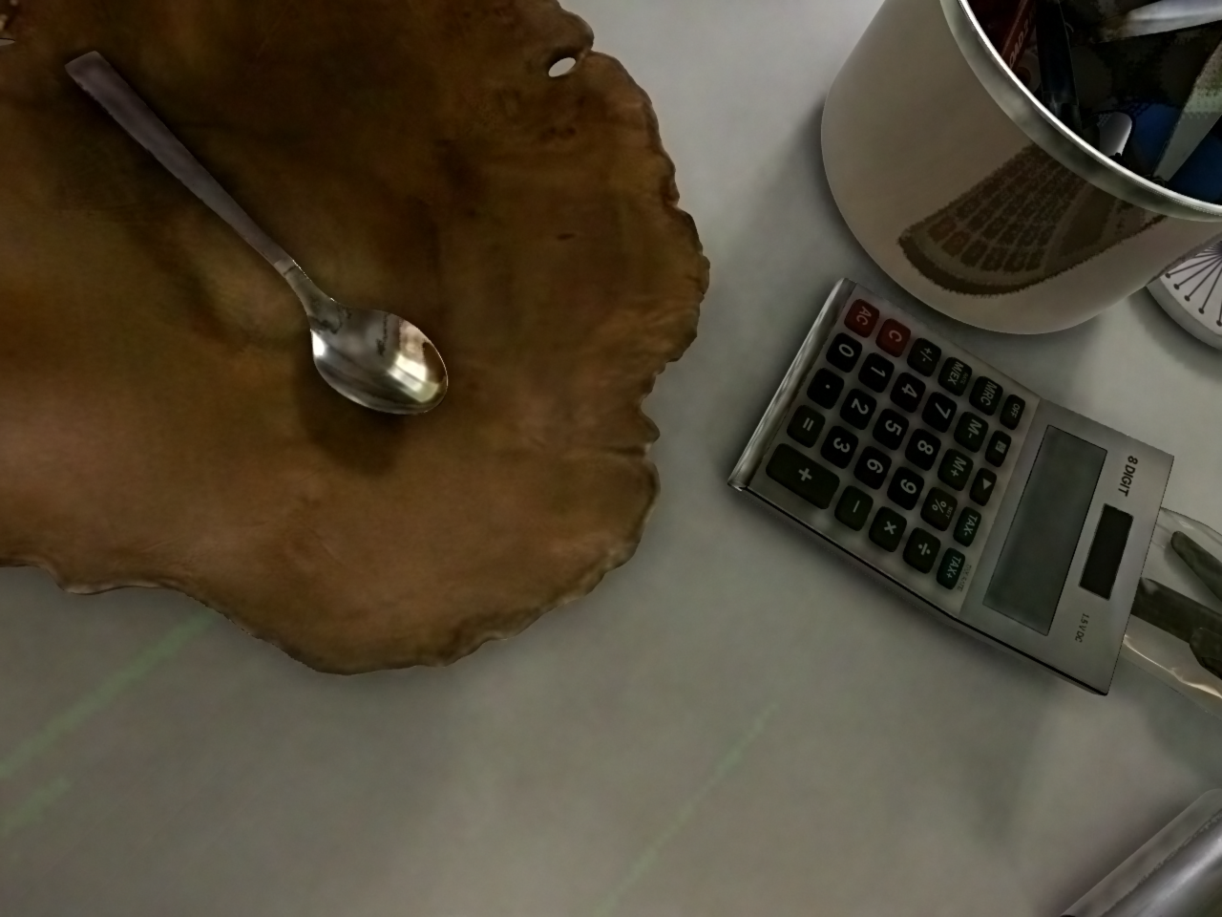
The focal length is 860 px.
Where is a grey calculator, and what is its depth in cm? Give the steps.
Location: (1005, 483)
Edge pixels: (779, 386), (1138, 583)
Apparent size = sqrt((1138 - 779)**2 + (583 - 386)**2) = 409 px
Real size ~ 14.3 cm
Depth = focal length * real size / apparent size = 860 * 14.3 / 409 = 30.1 cm
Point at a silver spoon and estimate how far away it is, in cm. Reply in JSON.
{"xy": [382, 368], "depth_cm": 27.2}
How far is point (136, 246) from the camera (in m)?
0.271
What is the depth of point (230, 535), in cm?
23.1
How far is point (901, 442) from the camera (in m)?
0.314
